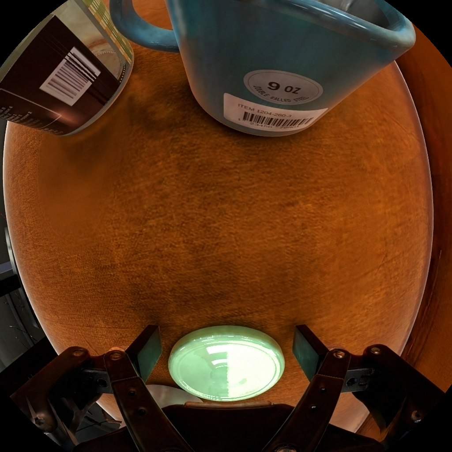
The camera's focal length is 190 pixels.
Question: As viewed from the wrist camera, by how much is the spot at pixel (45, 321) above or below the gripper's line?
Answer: 30 millimeters down.

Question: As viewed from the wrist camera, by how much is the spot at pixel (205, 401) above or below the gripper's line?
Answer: 91 millimeters down.

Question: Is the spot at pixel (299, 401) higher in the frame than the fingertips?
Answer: No.

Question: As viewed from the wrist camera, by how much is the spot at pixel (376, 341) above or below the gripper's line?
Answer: 40 millimeters down.

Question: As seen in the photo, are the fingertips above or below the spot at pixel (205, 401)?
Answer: Above.

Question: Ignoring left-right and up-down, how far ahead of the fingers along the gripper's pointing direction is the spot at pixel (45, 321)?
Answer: About 7 millimeters.

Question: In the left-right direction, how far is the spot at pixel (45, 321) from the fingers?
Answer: 199 millimeters left.

